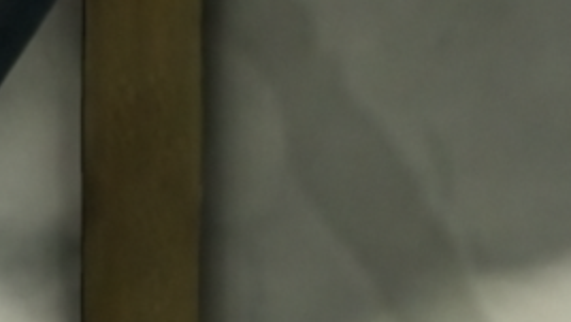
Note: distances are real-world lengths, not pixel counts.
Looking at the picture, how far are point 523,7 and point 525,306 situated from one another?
0.06 meters

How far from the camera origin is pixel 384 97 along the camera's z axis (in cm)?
22.7

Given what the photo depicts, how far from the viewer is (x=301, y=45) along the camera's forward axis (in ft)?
0.73

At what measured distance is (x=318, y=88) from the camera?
8.89 inches

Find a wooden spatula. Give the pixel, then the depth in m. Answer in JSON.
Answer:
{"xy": [162, 79], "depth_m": 0.216}

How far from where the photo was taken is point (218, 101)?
0.736ft

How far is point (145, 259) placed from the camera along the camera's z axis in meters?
0.22

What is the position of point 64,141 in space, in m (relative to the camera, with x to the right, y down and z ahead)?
(-0.043, -0.004, 0.223)

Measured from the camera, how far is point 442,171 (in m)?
0.23

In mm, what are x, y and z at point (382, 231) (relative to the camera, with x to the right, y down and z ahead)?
(19, 14, 232)

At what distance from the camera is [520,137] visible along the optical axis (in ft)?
0.76

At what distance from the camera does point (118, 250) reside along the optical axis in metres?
0.22

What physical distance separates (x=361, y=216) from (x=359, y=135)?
0.02m

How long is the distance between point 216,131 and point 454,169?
1.84 inches
